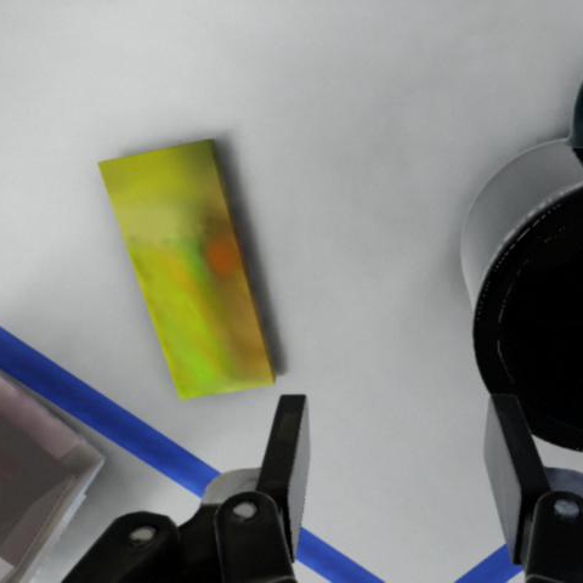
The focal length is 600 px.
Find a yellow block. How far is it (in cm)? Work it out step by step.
Pixel: (185, 275)
Edges: (155, 150), (219, 393)
Size in pixels = √((219 − 155)² + (393 − 150)²) = 251 px
True size ≈ 12.4 cm
Depth = focal length × true size / size in pixels = 600 × 12.4 / 251 = 29.6 cm
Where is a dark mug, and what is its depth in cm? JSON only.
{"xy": [578, 326], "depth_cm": 28.5}
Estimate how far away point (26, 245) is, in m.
0.295
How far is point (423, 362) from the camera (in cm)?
31.4
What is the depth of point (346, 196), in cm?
27.9
